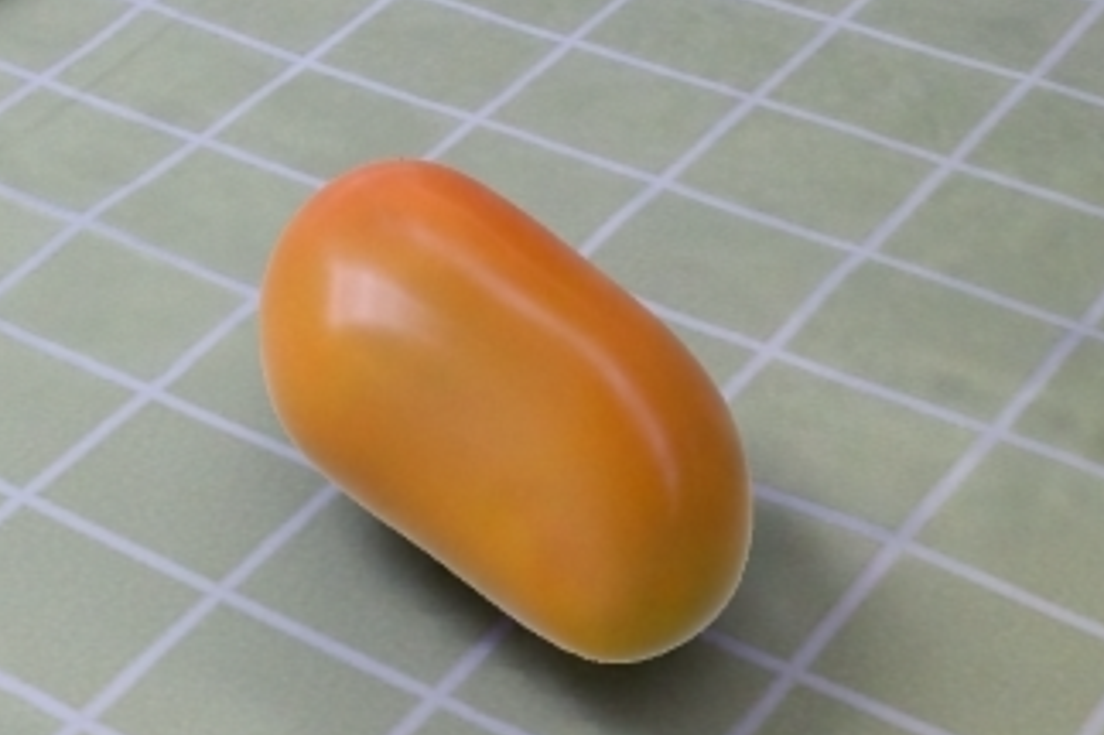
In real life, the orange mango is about 10.4 cm long.
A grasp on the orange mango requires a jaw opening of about 5.7 cm.
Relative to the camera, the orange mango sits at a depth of 45.8 cm.
